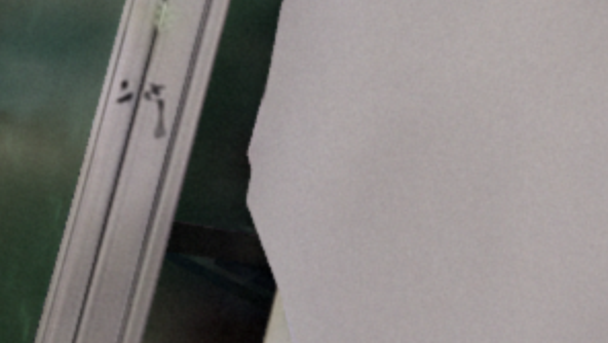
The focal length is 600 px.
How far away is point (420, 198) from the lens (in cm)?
30.2

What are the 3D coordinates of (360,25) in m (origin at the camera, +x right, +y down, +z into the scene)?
(0.036, -0.090, 0.372)

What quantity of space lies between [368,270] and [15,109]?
0.455 metres

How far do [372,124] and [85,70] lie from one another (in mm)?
246

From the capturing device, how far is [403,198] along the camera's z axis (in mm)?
311

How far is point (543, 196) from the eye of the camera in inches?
9.68

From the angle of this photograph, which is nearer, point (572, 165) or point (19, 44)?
point (572, 165)

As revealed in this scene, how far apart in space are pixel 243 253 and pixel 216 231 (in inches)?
3.27

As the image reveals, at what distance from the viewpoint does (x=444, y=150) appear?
295 millimetres

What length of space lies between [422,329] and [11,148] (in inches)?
18.56

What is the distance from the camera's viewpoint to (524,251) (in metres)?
0.247

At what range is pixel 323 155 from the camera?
14.66 inches

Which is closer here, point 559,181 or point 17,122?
point 559,181

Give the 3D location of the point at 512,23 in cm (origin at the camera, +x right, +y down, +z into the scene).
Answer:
(10.0, -7.1, 27.9)

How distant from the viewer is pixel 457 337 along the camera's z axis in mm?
265

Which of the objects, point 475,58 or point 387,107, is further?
point 387,107

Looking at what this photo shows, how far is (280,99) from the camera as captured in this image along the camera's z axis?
1.393 ft
